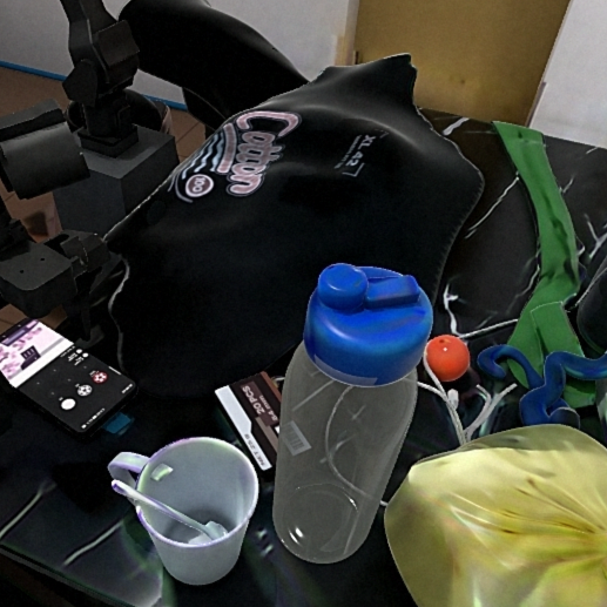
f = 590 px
Straight-line distance, the green cloth strap at (555, 281) to the plastic water bottle at (321, 481): 45.4 cm.
When the point at (530, 42) and the plastic water bottle at (321, 481) are compared by distance to the camera, the closer is the plastic water bottle at (321, 481).
The distance from the camera to the point at (194, 499) is 46.0 cm.
From the lens, the green cloth strap at (555, 281) is about 68.9 cm away.
From the lens, the black smartphone at (68, 393) is about 53.7 cm away.
When the point at (440, 540) and the point at (424, 63) are compared by camera distance, the farther is the point at (424, 63).
When the yellow plastic bag at (570, 602) and the point at (253, 56) are compared by camera distance, the farther is the point at (253, 56).
